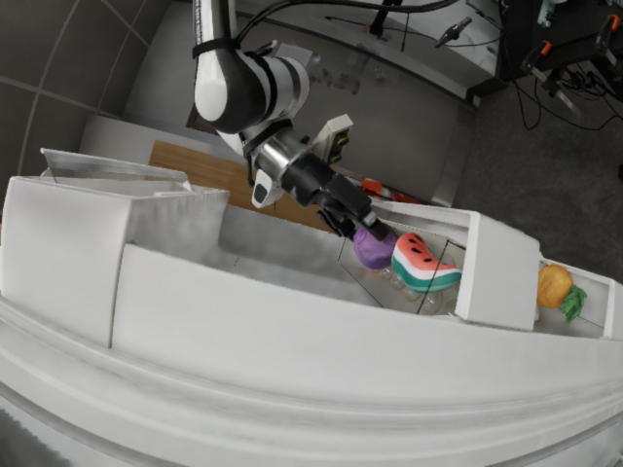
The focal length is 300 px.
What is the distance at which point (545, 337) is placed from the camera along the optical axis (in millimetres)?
213

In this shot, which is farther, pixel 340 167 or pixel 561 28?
pixel 340 167

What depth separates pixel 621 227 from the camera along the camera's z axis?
81.9cm

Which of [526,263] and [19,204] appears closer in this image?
[19,204]

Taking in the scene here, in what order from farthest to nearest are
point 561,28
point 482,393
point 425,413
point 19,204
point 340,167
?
point 340,167, point 561,28, point 482,393, point 425,413, point 19,204

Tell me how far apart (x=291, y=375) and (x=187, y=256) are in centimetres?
21.4

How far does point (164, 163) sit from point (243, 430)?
1631mm

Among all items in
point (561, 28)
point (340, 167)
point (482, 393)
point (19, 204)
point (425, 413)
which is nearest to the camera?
point (19, 204)

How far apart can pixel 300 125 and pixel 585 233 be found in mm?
1917

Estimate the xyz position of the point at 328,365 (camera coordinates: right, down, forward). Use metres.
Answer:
(0.011, 0.084, 0.178)

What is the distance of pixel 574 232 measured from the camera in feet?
3.604

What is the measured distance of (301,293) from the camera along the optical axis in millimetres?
171

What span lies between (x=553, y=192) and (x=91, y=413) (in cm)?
193.4

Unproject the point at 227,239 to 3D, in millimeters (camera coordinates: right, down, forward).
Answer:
(-170, 13, 586)

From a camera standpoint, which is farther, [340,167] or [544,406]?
[340,167]

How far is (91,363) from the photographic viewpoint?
0.471 ft

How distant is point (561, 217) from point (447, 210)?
1.538 m

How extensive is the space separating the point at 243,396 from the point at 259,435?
2.7 centimetres

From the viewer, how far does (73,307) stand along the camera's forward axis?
0.480 feet

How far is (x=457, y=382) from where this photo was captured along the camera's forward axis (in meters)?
0.197

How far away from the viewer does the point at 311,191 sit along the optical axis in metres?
0.419

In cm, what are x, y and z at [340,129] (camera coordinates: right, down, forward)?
(4.2, -15.1, 41.5)

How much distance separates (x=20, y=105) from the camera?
0.815m
